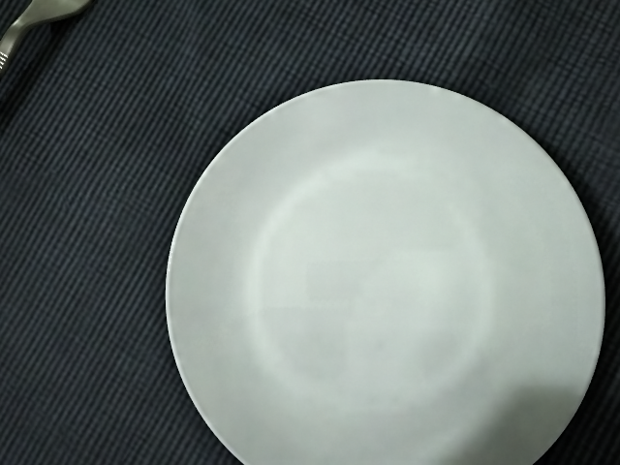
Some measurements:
Query: Along the viewing direction, how far away is the white plate at (x=447, y=277)?
A. 23.0 cm
B. 14.1 cm
Result: B.
Query: In this picture, how far from the camera is the spot at (x=608, y=270)?
A. 7.0 cm
B. 14.3 cm
Result: B.
Query: I want to know how far the spot at (x=341, y=149) is from the camera.
A. 31.2 cm
B. 14.8 cm
C. 7.1 cm
D. 3.4 cm
Result: B.
Query: depth of the spot at (x=590, y=369)
A. 12.9 cm
B. 7.9 cm
C. 21.1 cm
D. 34.4 cm
Result: A.
Query: Tell me the distance between the white plate at (x=447, y=277) and the spot at (x=341, y=149).
A. 2.8 cm
B. 5.5 cm
Result: B.
Query: Not the pixel distance, the real one: how far is the spot at (x=608, y=270) from the spot at (x=107, y=328)?
A. 10.1 cm
B. 17.7 cm
C. 30.9 cm
D. 54.0 cm
Result: B.
